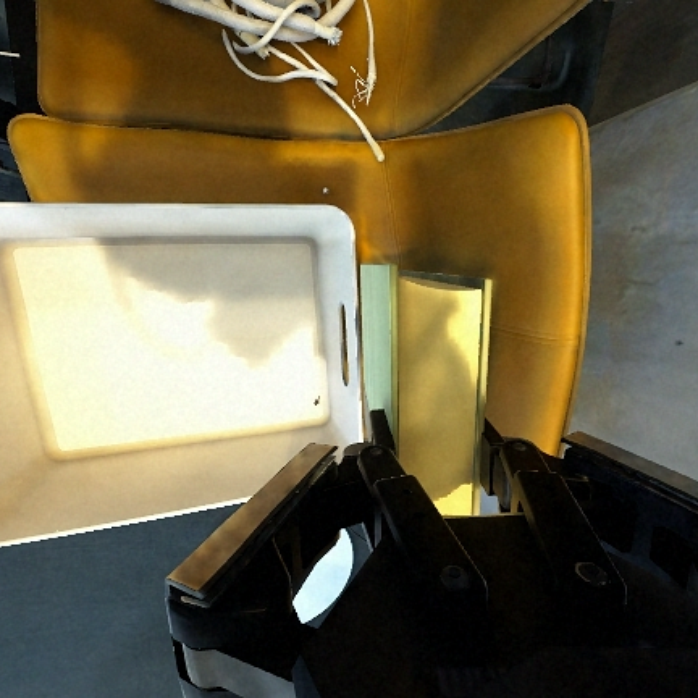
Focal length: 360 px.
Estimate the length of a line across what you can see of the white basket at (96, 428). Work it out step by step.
True size: about 30.4 cm
Opposite edges: (94, 203), (106, 528)
Size in pixels = sqrt((106 - 94)^2 + (528 - 203)^2) = 325 px
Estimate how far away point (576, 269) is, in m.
0.29
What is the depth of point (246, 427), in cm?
51.7
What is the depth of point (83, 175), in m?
0.40
